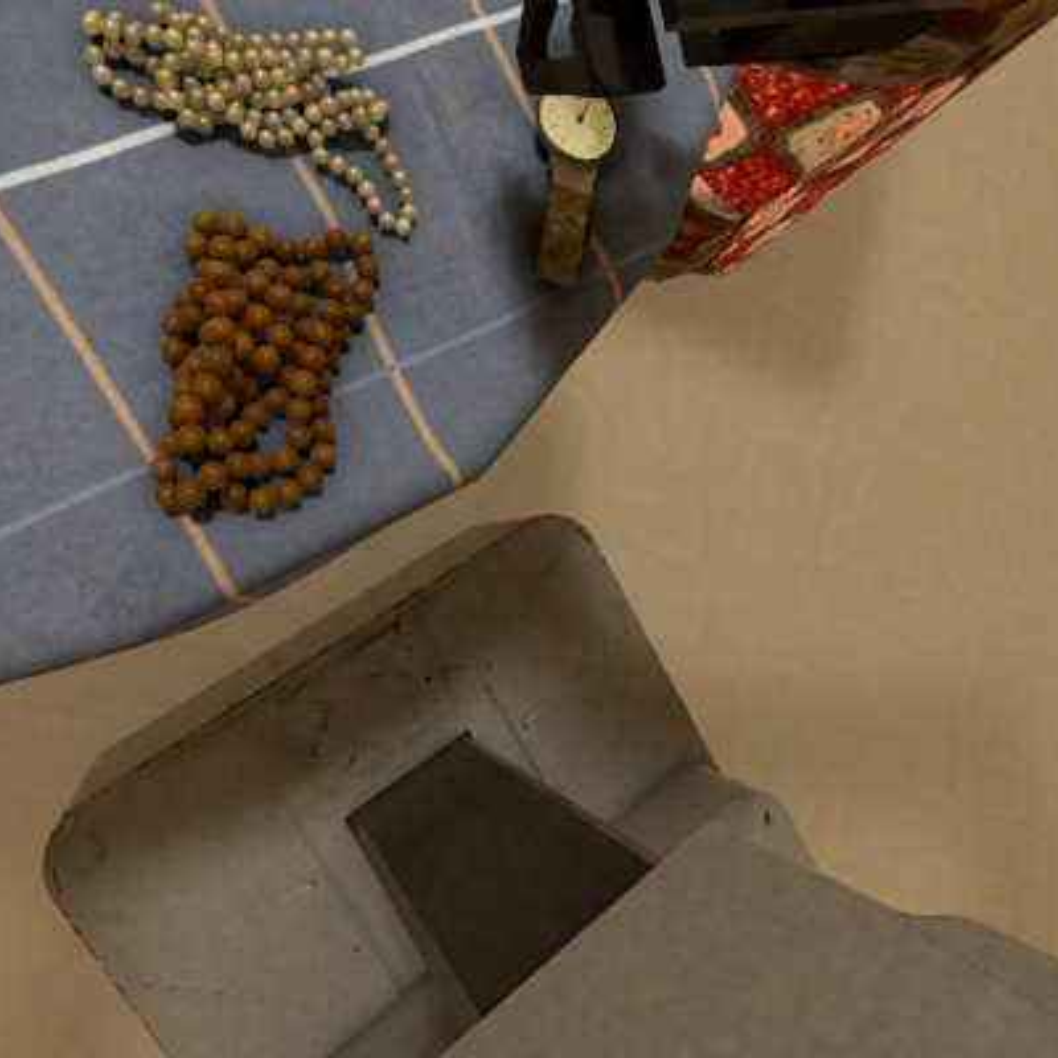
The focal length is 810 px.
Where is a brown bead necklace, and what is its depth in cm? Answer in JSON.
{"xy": [236, 355], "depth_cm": 25.0}
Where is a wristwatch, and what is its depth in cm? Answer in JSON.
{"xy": [580, 125], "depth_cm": 31.0}
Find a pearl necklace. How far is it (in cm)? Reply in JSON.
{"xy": [199, 56], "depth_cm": 25.6}
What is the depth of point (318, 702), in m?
0.647
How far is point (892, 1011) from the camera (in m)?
0.241
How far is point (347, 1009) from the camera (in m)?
0.644
